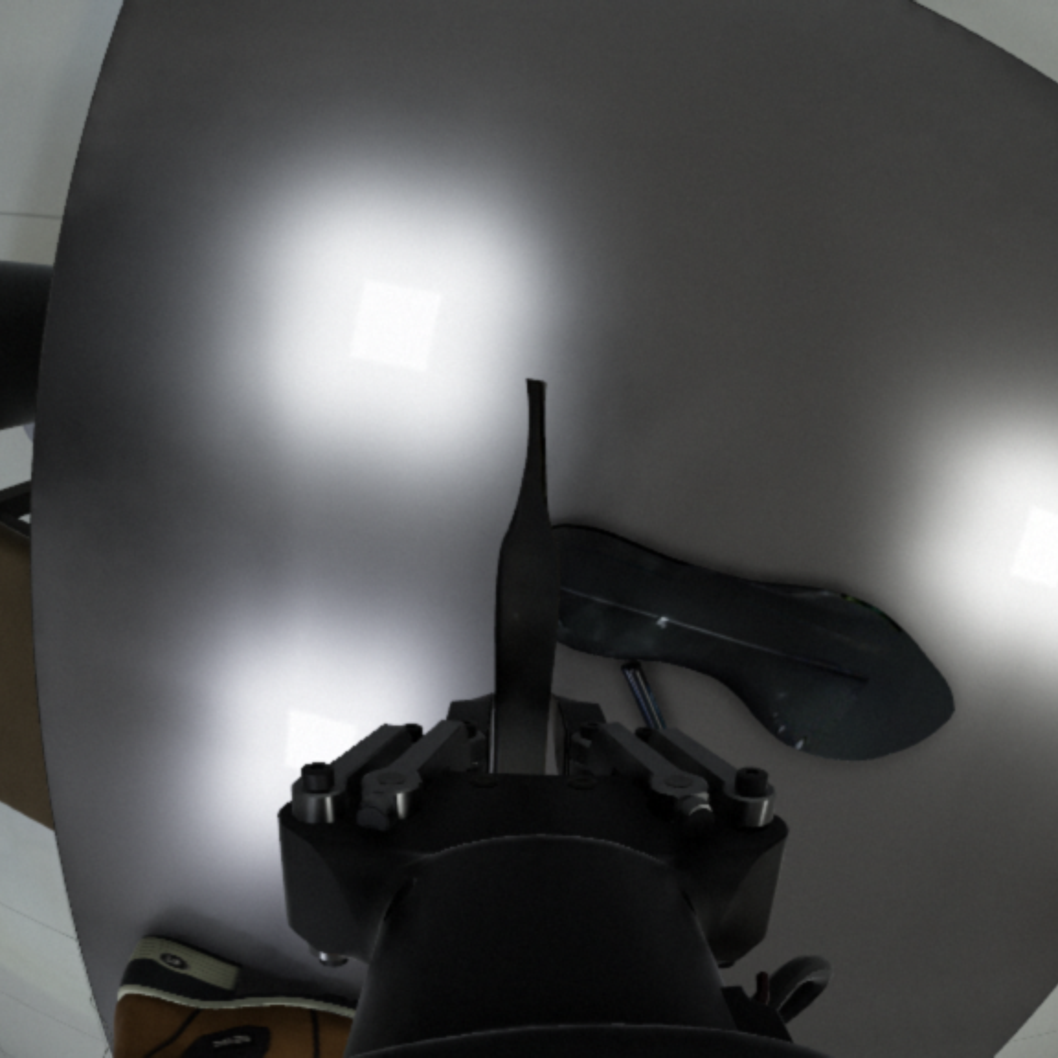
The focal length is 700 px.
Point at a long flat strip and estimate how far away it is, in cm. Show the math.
Location: (528, 706)
Edge pixels: (495, 574), (560, 578)
Span in pixels = √((560 - 495)² + (578 - 574)²) = 65 px
True span ≈ 2.0 cm
Distance = focal length · true span / span in pixels = 700 · 2.0 / 65 = 21.5 cm
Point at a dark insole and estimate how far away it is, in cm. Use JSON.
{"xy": [853, 708], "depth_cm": 34.0}
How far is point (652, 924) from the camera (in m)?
0.070
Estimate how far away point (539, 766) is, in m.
0.232
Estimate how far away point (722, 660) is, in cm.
33.5
